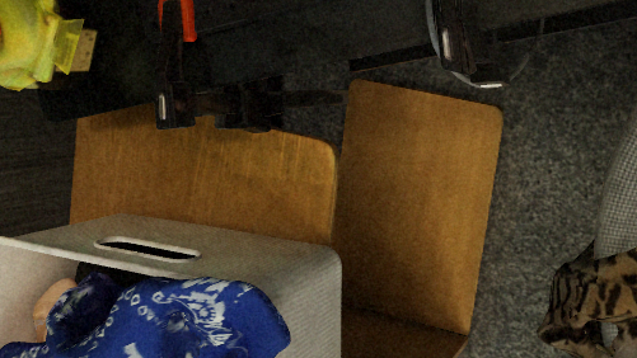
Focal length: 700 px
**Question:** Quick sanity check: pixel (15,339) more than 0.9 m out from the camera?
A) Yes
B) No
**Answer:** B) No

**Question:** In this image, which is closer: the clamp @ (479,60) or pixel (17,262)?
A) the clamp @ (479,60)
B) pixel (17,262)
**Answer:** A) the clamp @ (479,60)

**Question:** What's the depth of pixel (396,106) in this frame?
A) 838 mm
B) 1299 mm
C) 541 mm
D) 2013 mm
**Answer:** B) 1299 mm

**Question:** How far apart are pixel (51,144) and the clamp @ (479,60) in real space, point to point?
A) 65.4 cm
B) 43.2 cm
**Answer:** A) 65.4 cm

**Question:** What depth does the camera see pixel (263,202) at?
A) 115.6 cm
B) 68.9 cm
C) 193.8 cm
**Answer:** B) 68.9 cm

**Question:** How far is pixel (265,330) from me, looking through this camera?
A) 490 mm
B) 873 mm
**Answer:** A) 490 mm

